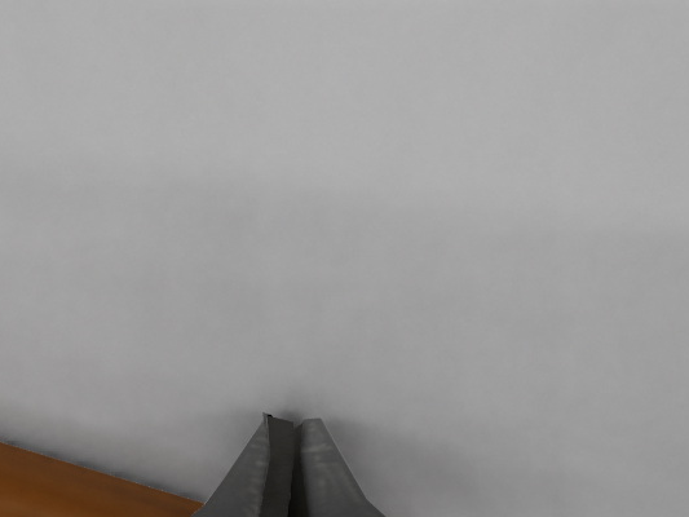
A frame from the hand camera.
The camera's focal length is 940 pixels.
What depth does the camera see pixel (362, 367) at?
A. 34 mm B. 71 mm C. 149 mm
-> C.
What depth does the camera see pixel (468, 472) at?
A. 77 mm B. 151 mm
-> B.
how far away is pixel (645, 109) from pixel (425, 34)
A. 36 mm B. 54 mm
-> A.
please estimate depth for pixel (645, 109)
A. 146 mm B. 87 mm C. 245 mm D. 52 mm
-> A.
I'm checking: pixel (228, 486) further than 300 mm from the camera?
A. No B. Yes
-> A.
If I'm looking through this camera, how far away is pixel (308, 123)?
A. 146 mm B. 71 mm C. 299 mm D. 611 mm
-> A.
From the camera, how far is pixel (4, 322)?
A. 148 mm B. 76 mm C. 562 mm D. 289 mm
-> A.
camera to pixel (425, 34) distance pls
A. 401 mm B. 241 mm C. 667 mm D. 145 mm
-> D.
